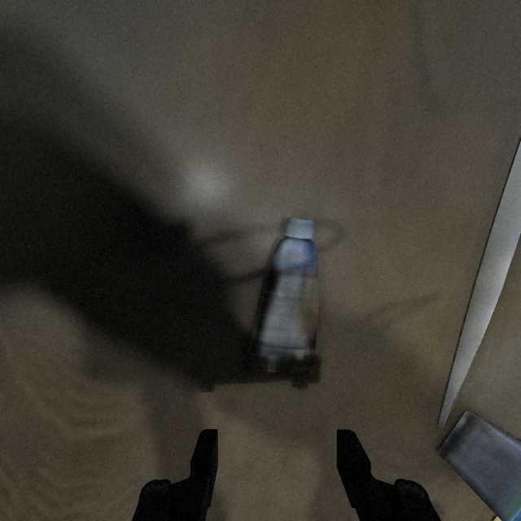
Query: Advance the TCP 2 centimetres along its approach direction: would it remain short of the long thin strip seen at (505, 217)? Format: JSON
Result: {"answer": true}
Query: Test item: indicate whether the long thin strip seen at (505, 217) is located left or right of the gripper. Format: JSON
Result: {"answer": "right"}
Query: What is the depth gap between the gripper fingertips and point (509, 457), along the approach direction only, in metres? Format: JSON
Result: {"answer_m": 0.033}
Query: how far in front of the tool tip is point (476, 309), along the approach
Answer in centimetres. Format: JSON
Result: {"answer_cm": 4.8}
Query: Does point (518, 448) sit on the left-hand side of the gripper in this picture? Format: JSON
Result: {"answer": false}
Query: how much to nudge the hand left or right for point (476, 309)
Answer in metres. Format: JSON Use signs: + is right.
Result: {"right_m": 0.136}
